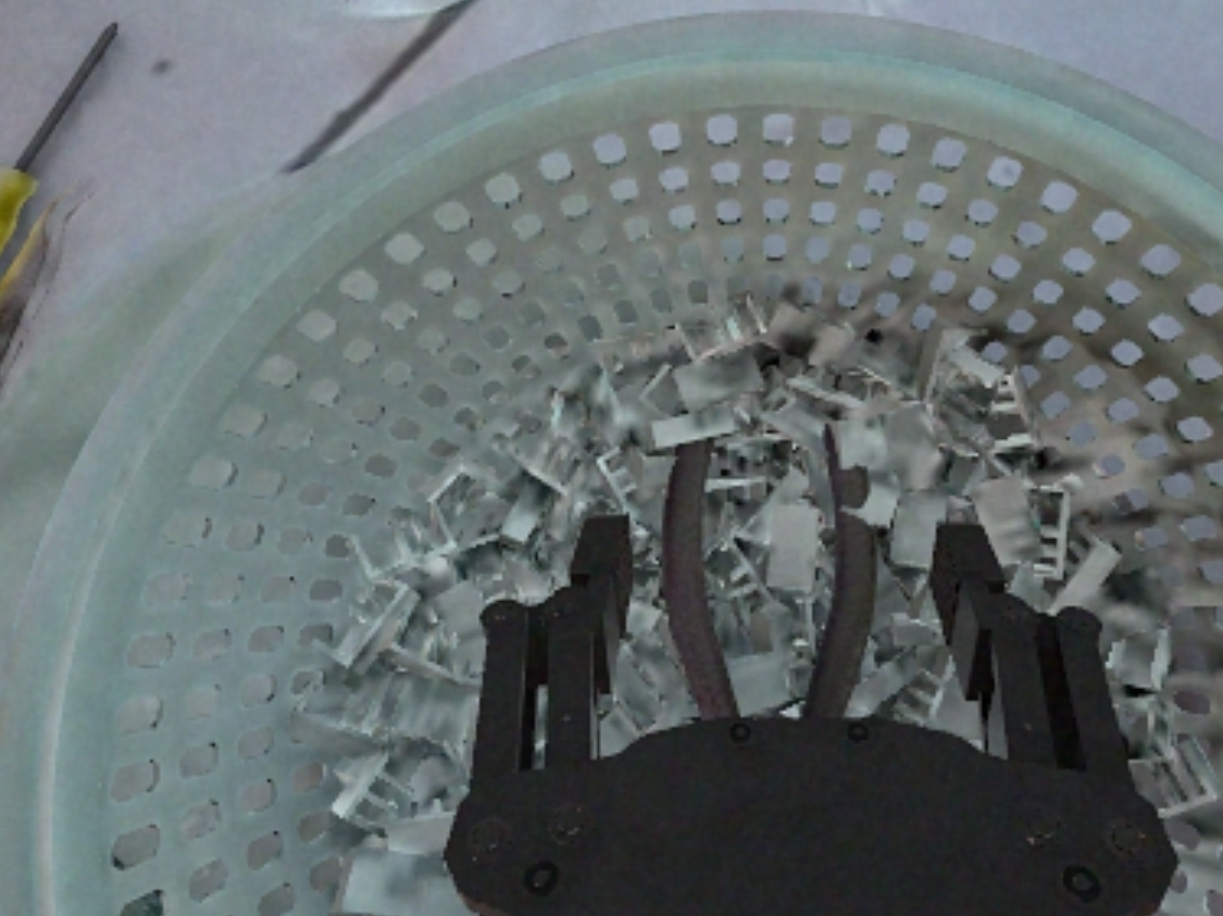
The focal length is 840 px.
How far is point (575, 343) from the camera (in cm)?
20.2
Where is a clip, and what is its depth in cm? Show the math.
Location: (905, 438)
Edge pixels: (901, 408), (925, 488)
Size in the image = √((925 − 901)² + (488 − 408)²) = 84 px
Real size ≈ 2.0 cm
Depth = focal length × real size ÷ size in the image = 840 × 2.0 ÷ 84 = 20.0 cm
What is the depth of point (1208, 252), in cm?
14.9
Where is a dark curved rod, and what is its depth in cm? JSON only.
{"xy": [693, 601], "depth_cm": 19.5}
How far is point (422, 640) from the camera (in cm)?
19.4
